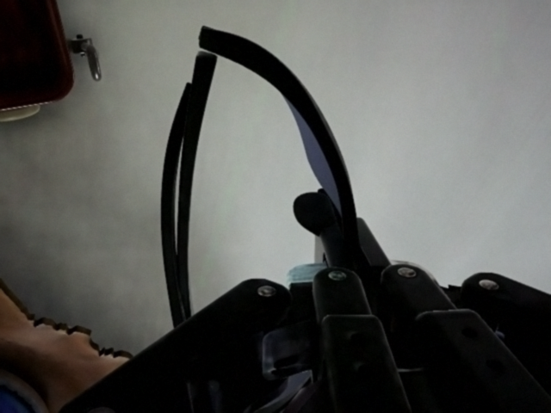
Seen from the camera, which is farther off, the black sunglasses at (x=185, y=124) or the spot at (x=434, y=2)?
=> Between the black sunglasses at (x=185, y=124) and the spot at (x=434, y=2), the object deeper in the scene is the spot at (x=434, y=2).
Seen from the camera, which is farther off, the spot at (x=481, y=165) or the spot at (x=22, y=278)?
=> Between the spot at (x=481, y=165) and the spot at (x=22, y=278), the object deeper in the scene is the spot at (x=481, y=165).
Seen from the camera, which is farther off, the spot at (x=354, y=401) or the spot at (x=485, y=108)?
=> Between the spot at (x=354, y=401) and the spot at (x=485, y=108), the object deeper in the scene is the spot at (x=485, y=108).
